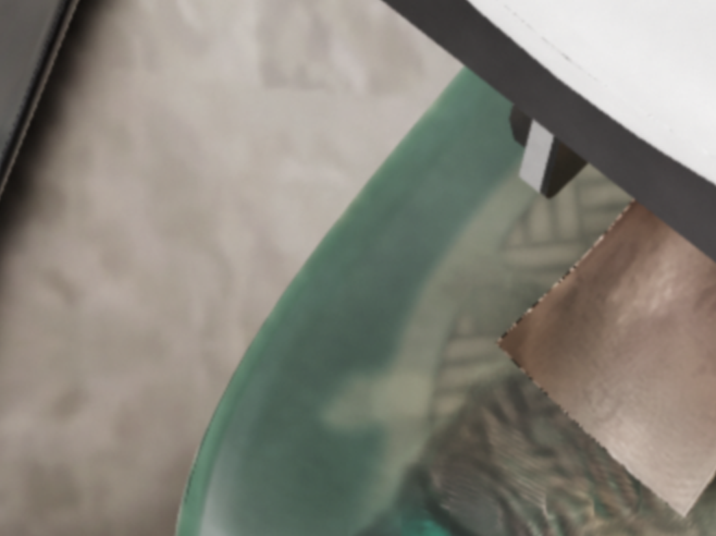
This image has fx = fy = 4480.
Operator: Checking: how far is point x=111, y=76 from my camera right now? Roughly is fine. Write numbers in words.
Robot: one hundred centimetres
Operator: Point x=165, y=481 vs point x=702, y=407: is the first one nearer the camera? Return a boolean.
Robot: false
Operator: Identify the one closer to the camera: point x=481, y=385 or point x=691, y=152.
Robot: point x=691, y=152
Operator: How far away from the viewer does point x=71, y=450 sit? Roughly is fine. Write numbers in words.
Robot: ninety-seven centimetres
